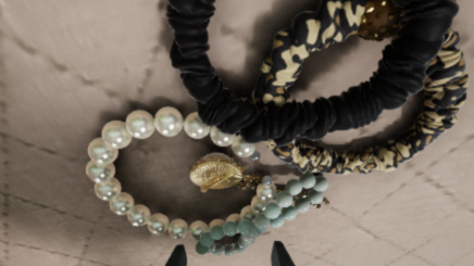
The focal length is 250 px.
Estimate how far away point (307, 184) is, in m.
0.10
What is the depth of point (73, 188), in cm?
10.4
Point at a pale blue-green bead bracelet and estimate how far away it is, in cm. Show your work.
Pixel: (249, 232)
Edge pixels: (202, 255), (327, 179)
Span in the image = sqrt((327 - 202)^2 + (255 - 179)^2) = 146 px
Actual span ≈ 6.1 cm
Distance = focal length * actual span / span in the image = 250 * 6.1 / 146 = 10.4 cm
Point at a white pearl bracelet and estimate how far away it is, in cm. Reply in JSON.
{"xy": [167, 118], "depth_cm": 7.3}
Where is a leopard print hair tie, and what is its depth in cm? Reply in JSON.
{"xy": [438, 108], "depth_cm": 7.3}
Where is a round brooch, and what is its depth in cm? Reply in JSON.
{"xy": [227, 174], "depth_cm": 8.2}
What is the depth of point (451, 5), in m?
0.05
